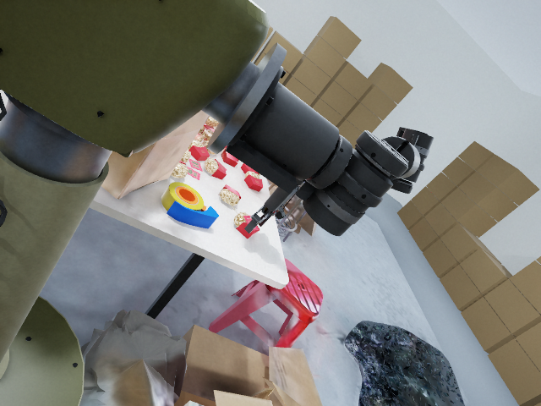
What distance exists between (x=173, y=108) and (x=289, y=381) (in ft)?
4.390

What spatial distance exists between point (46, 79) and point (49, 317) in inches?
31.51

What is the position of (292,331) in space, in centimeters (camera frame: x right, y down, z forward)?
(10.1, 60.3, 161.3)

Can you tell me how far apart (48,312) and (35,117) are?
2.452 feet

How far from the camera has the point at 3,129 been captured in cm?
43.6

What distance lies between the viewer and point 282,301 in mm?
1583

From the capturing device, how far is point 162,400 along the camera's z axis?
107.1 centimetres

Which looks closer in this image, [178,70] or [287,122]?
[178,70]

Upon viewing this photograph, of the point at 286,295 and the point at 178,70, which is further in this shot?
the point at 286,295

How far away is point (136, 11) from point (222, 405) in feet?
3.248

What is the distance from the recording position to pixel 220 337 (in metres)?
1.507

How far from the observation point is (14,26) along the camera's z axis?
0.339 meters

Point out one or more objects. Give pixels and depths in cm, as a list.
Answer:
- red box (214,168): 128.7 cm
- red plastic stool (259,293): 161.8 cm

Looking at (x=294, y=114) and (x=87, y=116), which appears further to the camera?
(x=294, y=114)

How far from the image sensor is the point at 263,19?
1.231 feet

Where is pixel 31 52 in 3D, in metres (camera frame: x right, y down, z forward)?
(-0.243, -0.153, 0.350)

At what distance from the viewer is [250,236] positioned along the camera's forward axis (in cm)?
112.9

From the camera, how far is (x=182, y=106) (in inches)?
15.56
